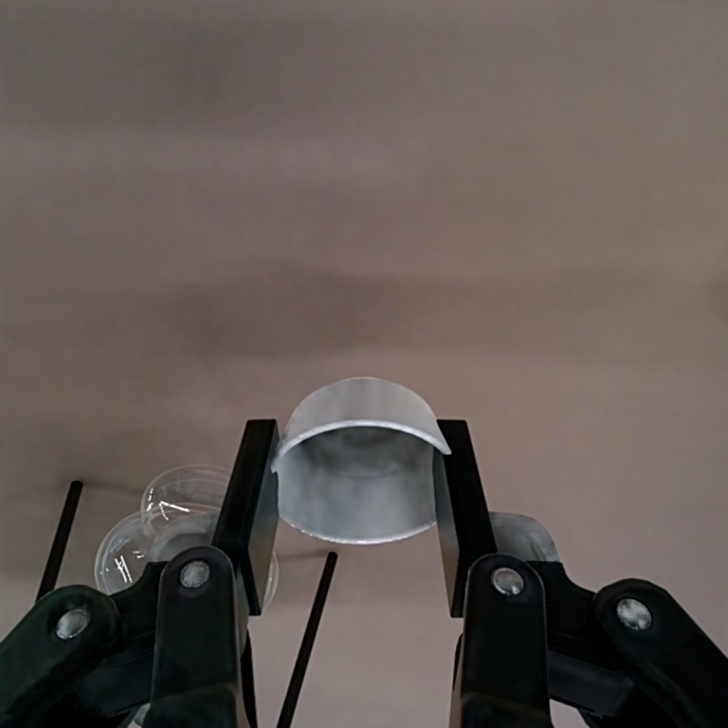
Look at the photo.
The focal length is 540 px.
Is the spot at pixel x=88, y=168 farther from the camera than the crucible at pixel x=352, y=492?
Yes.

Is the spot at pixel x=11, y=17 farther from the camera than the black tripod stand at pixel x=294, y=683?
No.

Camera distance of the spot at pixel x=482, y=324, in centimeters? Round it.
20 cm.

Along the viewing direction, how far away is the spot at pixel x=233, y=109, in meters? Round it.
0.16 m.

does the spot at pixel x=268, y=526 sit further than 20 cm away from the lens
No.

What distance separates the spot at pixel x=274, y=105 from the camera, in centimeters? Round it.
16 cm.

